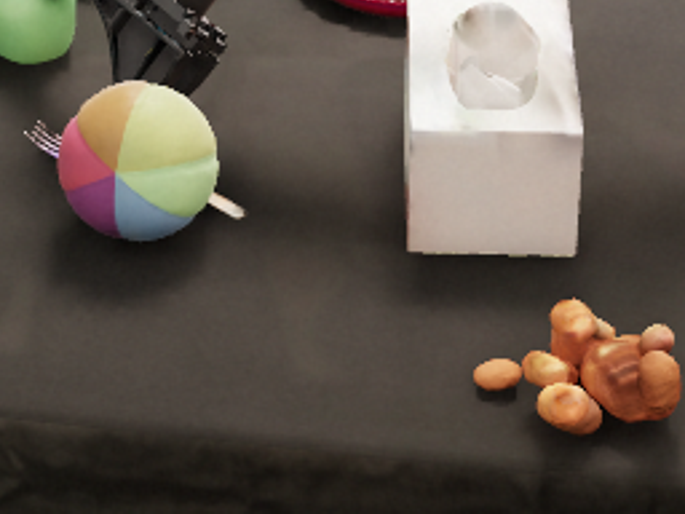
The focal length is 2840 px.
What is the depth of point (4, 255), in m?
1.96
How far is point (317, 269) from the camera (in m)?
1.93
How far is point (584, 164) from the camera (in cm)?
203.5
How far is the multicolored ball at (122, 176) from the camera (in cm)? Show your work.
Actual size: about 11.1 cm
Endpoints: (80, 219), (195, 104)
Apparent size = sqrt((195 - 80)^2 + (219 - 104)^2) = 163 px
Distance = focal length * actual size / apparent size = 2840 * 11.1 / 163 = 193.4 cm
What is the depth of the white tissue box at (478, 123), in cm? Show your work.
Actual size: about 11.8 cm
Endpoints: (404, 123), (582, 123)
Apparent size = 582 - 404 = 178 px
Distance = focal length * actual size / apparent size = 2840 * 11.8 / 178 = 188.3 cm
